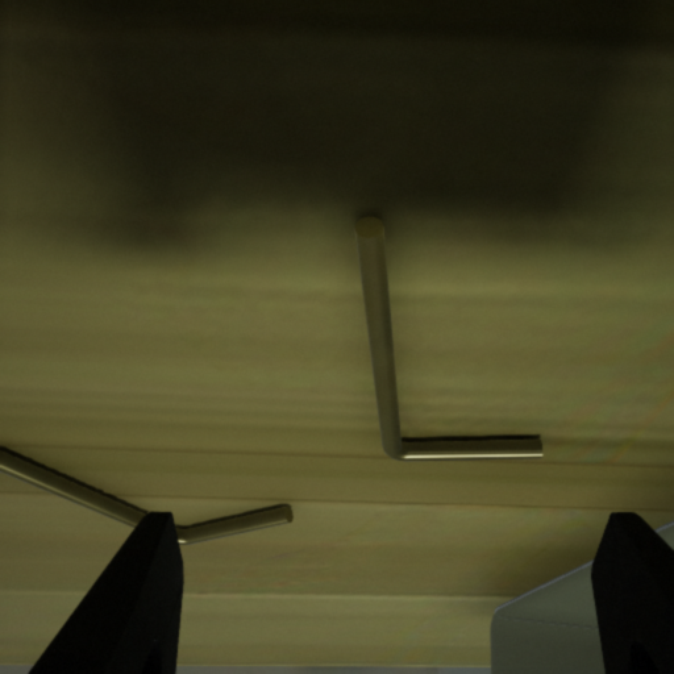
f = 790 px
**Question:** From point (x=441, y=175), how far is the hex key near (x=502, y=449)?
A) 184mm
B) 86mm
**Answer:** B) 86mm

**Question:** how far point (x=269, y=462) from point (x=9, y=506)
A) 274mm
B) 76mm
C) 145mm
**Answer:** B) 76mm

**Question:** distance from point (x=589, y=163) to point (x=256, y=248)?
A) 35mm
B) 23mm
C) 53mm
**Answer:** C) 53mm

**Question:** The hex key near (x=502, y=449): how much farther than point (x=589, y=163)?
A) 254mm
B) 131mm
C) 493mm
D) 68mm
**Answer:** D) 68mm

**Question:** the depth at point (x=441, y=175)?
A) 54mm
B) 117mm
C) 254mm
**Answer:** B) 117mm

**Question:** Depth to point (x=410, y=188), please.
A) 119mm
B) 195mm
C) 73mm
D) 319mm
**Answer:** A) 119mm

**Question:** Taking 80mm as the threshold, is point (x=269, y=462) beyond it from the camera?
A) No
B) Yes
**Answer:** B) Yes

